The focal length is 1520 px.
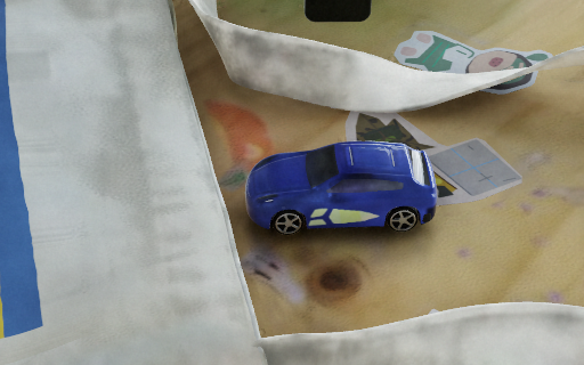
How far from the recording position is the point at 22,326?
49.8 centimetres

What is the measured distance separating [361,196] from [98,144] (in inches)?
4.17

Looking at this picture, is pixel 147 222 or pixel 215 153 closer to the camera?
pixel 147 222

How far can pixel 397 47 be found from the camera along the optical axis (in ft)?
2.136

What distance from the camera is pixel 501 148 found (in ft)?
1.949

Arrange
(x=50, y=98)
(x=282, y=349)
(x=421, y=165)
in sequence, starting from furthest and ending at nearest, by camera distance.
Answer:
1. (x=50, y=98)
2. (x=421, y=165)
3. (x=282, y=349)

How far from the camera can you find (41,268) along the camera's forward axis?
0.524 m

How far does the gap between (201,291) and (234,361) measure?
0.094ft

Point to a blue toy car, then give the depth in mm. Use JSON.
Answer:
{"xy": [310, 188], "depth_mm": 542}

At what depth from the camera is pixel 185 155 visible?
572 mm

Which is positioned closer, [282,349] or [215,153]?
[282,349]

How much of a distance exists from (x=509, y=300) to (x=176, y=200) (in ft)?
0.404

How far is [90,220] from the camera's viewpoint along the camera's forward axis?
0.545 m

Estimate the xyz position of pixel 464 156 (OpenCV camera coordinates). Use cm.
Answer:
(6.7, -1.0, 58.9)

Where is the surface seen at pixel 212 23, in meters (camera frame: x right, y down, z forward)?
(-0.032, -0.065, 0.620)

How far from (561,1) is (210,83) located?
0.171 m

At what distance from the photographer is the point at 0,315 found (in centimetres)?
50.5

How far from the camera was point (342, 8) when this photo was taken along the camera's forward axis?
499 millimetres
